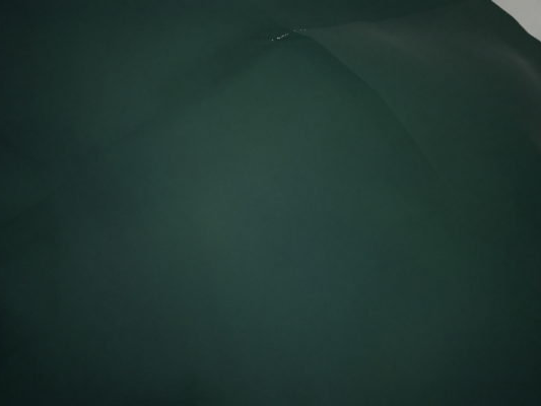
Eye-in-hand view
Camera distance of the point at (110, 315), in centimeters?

12

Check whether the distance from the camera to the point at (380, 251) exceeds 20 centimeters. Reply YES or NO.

NO

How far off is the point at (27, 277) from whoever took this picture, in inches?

5

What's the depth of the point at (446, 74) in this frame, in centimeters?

15

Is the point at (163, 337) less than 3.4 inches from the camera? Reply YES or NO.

NO

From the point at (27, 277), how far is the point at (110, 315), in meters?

0.02

